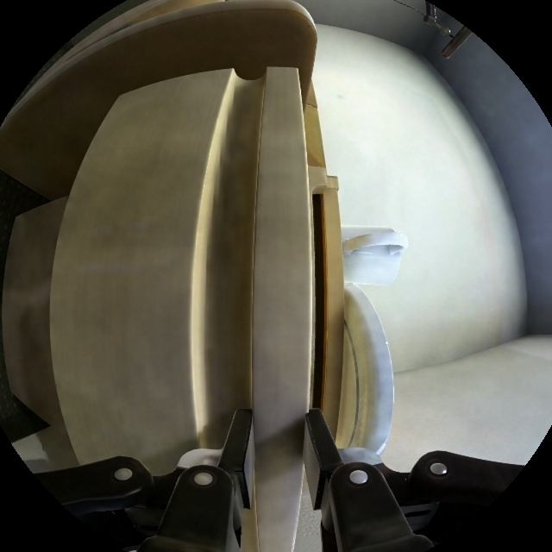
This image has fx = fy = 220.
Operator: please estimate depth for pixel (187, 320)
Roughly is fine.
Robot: about 7 centimeters
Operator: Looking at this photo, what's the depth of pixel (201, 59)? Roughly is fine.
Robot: about 13 centimeters
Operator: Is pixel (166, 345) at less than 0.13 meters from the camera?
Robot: yep
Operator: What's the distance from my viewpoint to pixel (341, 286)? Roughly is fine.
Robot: about 21 centimeters
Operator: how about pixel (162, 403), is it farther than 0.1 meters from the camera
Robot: nope
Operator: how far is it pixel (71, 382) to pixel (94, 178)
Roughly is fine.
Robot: about 11 centimeters
